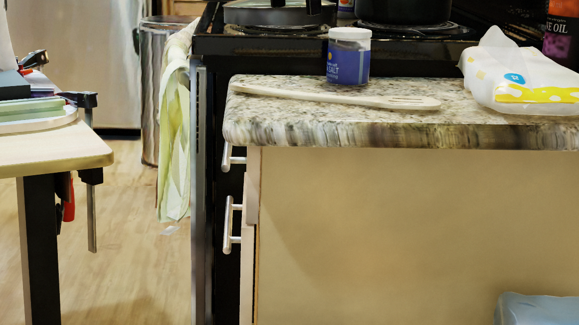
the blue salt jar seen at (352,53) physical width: 0.066 m
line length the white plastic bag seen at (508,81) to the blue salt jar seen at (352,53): 0.253 m
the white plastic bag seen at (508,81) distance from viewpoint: 0.950 m
